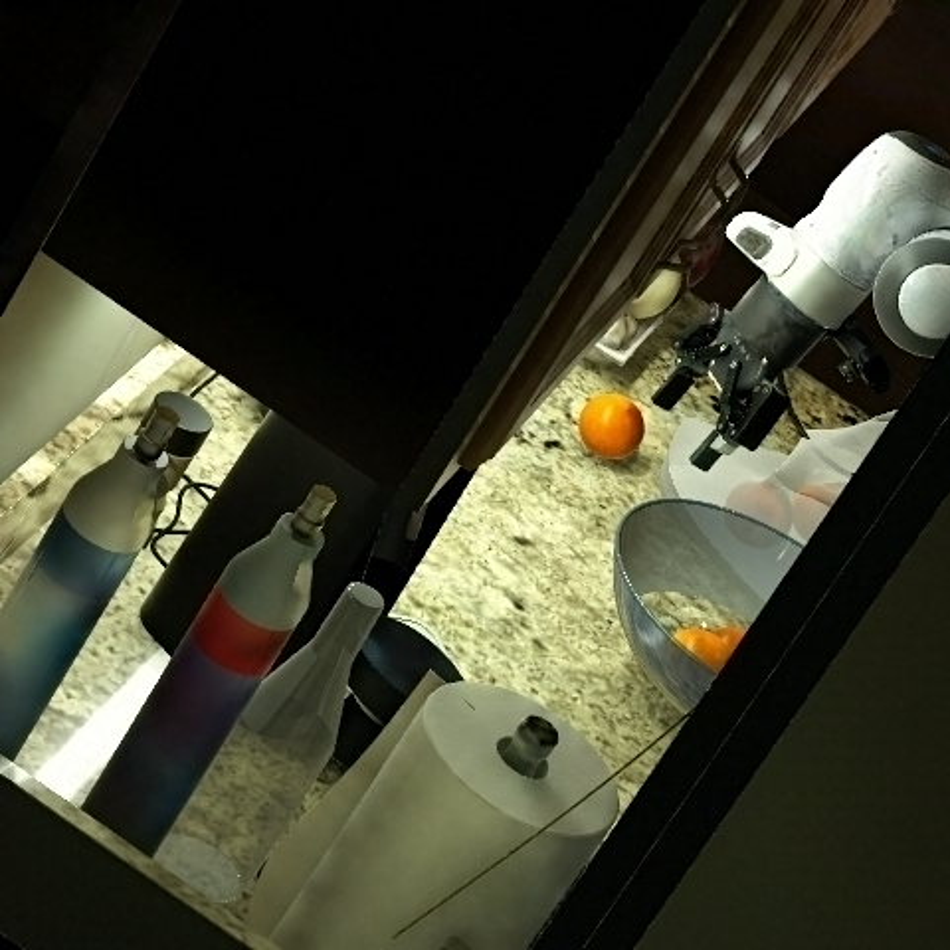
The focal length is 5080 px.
Operator: How wide must the gripper open to fit around the round orange fruit at column 618, row 424? I need it in centimetres. Number only.
Robot: 6
